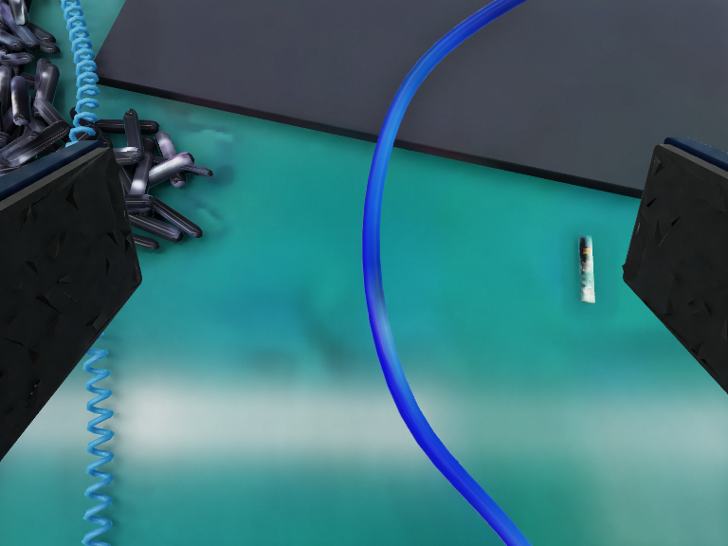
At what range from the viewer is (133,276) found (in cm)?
9.3

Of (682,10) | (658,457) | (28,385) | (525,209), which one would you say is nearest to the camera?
(28,385)

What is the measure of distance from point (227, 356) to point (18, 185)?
0.430ft

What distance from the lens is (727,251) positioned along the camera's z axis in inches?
2.71

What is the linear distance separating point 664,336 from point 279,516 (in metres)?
0.146

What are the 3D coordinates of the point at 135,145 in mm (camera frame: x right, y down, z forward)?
(-93, -52, 213)

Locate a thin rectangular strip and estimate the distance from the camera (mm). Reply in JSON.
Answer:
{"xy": [583, 257], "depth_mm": 194}

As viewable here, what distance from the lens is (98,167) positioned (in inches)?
3.20

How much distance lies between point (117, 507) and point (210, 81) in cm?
16.8

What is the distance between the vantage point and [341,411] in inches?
7.16

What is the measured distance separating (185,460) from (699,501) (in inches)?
6.60

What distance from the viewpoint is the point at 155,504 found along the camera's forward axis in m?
0.175

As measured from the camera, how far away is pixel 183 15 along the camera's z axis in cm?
23.8

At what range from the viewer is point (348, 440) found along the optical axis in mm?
179

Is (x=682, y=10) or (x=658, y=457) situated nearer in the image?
(x=658, y=457)

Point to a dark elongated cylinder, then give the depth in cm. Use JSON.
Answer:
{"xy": [17, 94], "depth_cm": 21.9}

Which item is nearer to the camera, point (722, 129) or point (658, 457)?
point (658, 457)

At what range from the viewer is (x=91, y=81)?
221 mm

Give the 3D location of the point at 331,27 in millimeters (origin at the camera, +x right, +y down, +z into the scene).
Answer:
(-14, -108, 231)
